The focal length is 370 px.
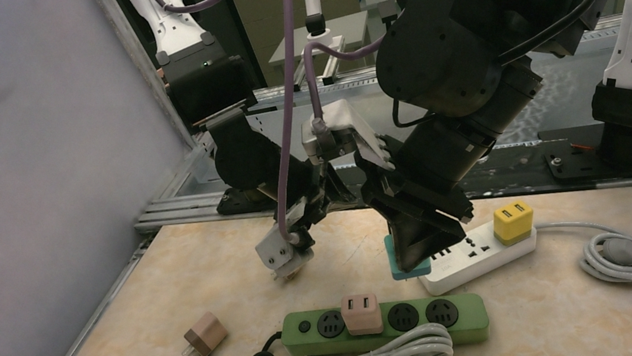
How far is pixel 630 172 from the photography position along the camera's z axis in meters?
0.53

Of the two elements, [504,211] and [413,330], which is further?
[504,211]

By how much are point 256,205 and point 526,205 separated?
1.515ft

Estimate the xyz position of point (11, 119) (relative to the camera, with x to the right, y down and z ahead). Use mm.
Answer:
(-505, -96, 613)

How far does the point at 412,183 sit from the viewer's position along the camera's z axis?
0.944 ft

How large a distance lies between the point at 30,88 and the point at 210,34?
46.0cm

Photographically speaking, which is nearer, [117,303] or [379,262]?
[379,262]

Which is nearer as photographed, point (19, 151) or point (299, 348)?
point (299, 348)

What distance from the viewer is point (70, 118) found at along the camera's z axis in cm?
71.3

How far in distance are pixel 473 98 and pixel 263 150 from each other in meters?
0.18

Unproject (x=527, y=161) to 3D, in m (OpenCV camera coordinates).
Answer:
(0.356, -0.028, 0.621)

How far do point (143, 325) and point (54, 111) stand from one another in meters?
0.42

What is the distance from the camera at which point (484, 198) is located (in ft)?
1.97

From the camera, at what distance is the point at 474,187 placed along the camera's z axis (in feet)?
2.02

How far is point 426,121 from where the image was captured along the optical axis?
0.30 meters

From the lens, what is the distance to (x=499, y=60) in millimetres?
230

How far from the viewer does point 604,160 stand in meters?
0.55
